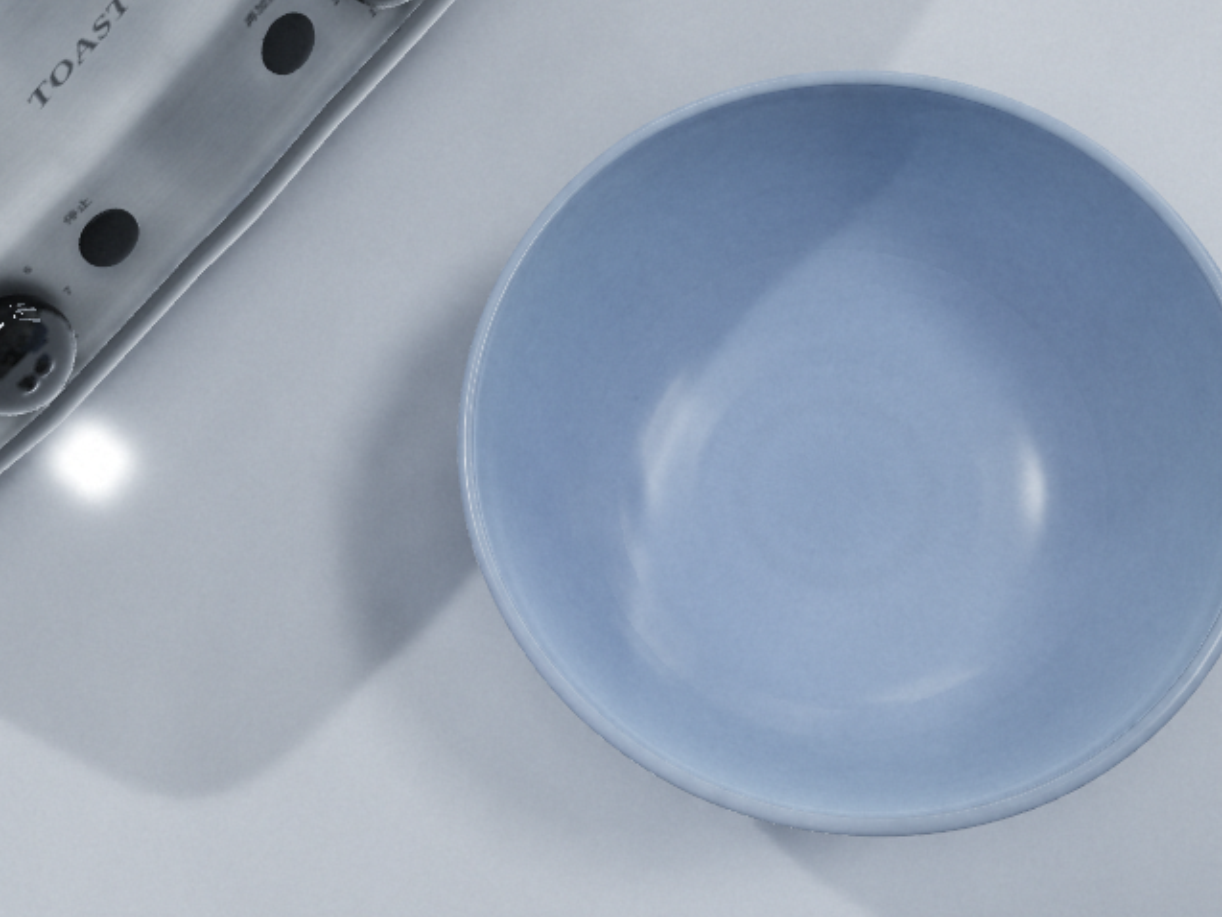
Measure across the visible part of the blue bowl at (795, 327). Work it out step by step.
Physical size ~ 13.3 cm
Edges: (865, 69), (865, 835)
Apparent size = 835 - 69 = 766 px
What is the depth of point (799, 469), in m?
0.333
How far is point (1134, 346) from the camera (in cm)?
30.5
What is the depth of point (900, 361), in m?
0.334
